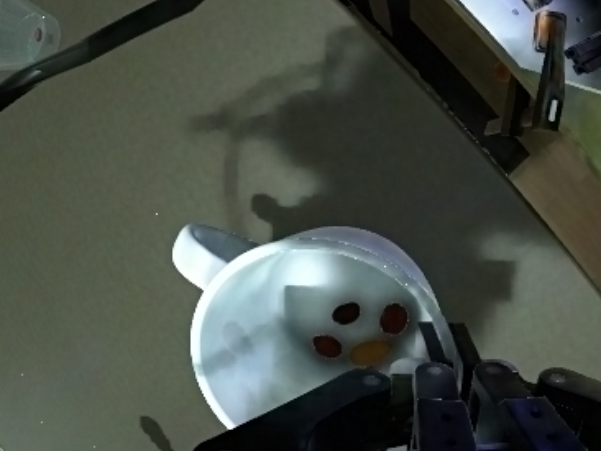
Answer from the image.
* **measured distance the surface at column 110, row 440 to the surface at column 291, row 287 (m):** 0.320
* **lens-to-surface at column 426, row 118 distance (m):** 0.272
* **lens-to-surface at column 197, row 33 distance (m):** 0.302
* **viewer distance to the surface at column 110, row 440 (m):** 0.386
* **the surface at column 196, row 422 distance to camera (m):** 0.353
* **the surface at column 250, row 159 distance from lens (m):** 0.305
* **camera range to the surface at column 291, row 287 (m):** 0.209
